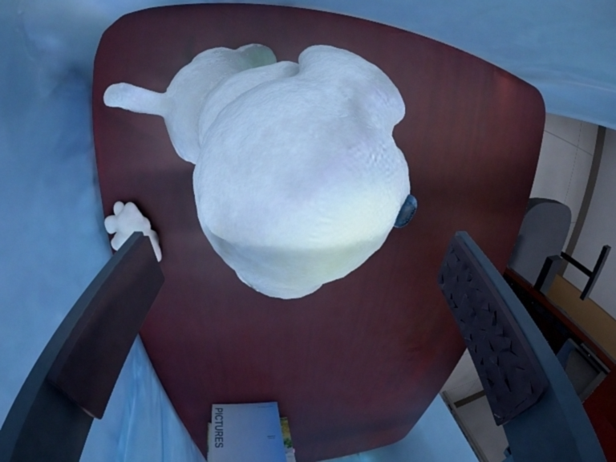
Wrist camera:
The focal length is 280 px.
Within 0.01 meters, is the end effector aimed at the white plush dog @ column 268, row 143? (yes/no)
no
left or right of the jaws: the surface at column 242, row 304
Confirmed: left.
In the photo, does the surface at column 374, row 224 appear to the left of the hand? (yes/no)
no
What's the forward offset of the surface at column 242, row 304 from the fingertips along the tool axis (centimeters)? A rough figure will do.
Estimated 17 centimeters.
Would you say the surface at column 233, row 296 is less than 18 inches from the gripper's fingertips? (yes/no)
yes
